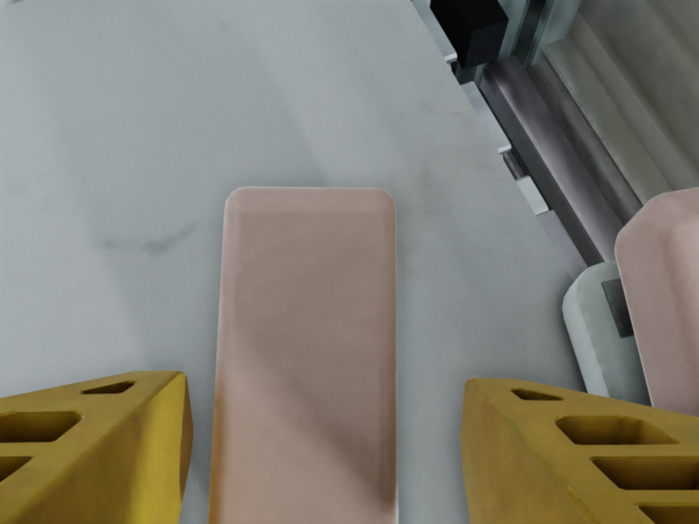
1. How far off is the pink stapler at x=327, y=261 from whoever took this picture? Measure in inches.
About 3.9 inches.
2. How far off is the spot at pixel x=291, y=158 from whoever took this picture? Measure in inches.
About 6.0 inches.
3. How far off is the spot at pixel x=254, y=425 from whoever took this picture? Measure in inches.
About 3.7 inches.
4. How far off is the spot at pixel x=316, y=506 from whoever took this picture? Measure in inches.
About 3.6 inches.
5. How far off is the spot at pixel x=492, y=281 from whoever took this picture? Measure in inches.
About 5.6 inches.
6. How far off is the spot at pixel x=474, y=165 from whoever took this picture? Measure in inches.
About 6.0 inches.
